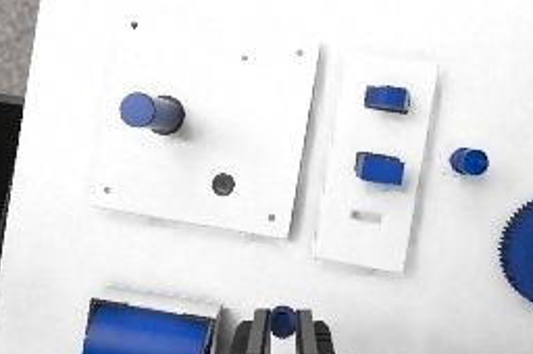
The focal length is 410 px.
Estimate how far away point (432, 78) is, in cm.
22.3
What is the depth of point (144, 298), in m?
0.223
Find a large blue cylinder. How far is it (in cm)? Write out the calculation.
Pixel: (155, 352)
Endpoints: (87, 333), (205, 353)
Size in pixels = √((205 − 87)² + (353 − 333)²) = 120 px
Real size ≈ 5.9 cm
Distance from the camera = focal length × real size ÷ size in pixels = 410 × 5.9 ÷ 120 = 20.2 cm
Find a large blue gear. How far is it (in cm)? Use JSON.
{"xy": [527, 261], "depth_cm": 22.4}
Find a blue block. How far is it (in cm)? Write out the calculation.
Pixel: (394, 98)
Endpoints: (368, 93), (407, 100)
Size in pixels = √((407 − 368)² + (100 − 93)²) = 40 px
Real size ≈ 2.1 cm
Distance from the camera = focal length × real size ÷ size in pixels = 410 × 2.1 ÷ 40 = 21.5 cm
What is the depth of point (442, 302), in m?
0.234
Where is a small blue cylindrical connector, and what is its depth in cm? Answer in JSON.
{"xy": [479, 161], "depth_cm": 19.9}
